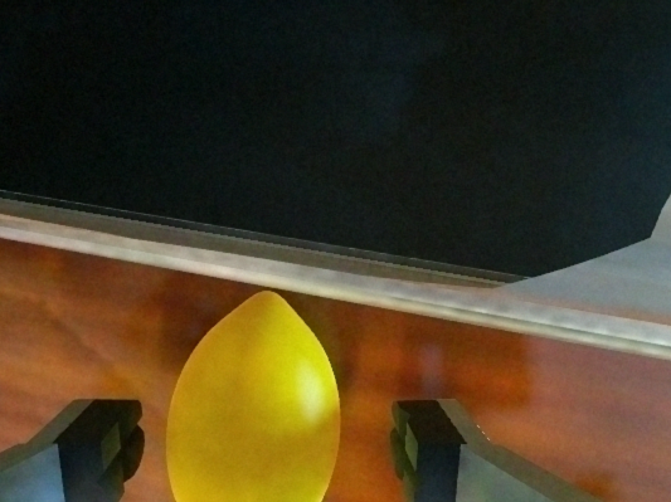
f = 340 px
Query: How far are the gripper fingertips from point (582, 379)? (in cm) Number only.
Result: 8.7
